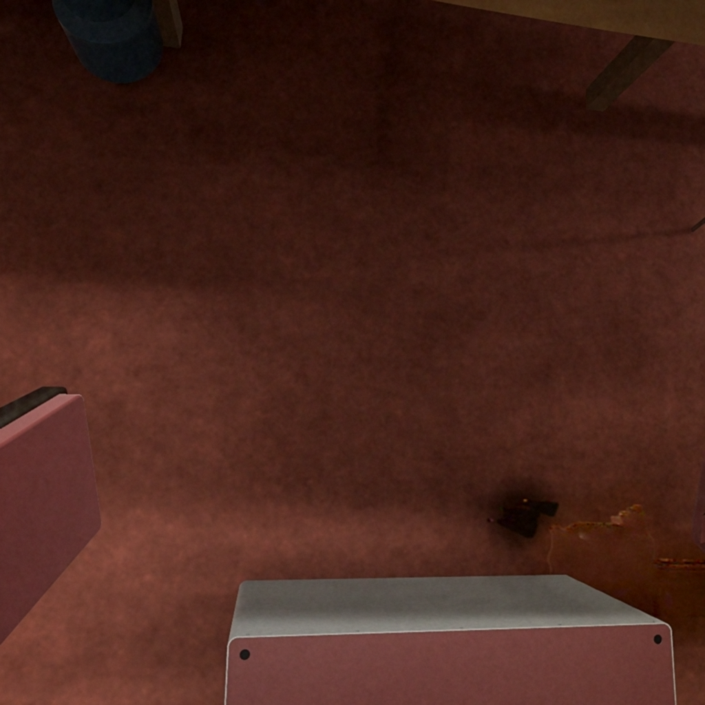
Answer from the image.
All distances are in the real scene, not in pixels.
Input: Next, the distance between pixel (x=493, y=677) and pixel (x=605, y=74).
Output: 1102 mm.
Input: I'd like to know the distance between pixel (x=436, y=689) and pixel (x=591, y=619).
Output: 232 mm.
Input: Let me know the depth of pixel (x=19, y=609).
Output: 63 mm.
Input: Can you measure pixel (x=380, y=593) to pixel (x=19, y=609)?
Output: 851 mm.
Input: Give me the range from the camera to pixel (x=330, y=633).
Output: 670 mm.
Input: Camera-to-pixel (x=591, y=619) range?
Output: 741 mm.
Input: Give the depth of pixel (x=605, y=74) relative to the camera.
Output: 1108 mm.
